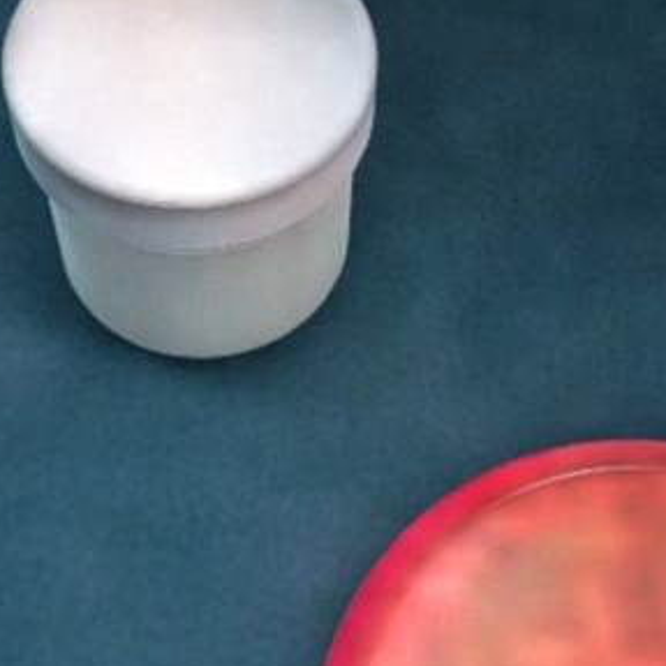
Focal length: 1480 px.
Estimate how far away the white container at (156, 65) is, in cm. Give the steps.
True size ~ 4.8 cm
Edge pixels: (16, 137), (369, 137)
Size in pixels = 369 - 16 = 353 px
Distance = focal length * true size / size in pixels = 1480 * 4.8 / 353 = 20.1 cm
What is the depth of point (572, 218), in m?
0.25
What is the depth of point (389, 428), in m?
0.23
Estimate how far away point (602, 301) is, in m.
0.25
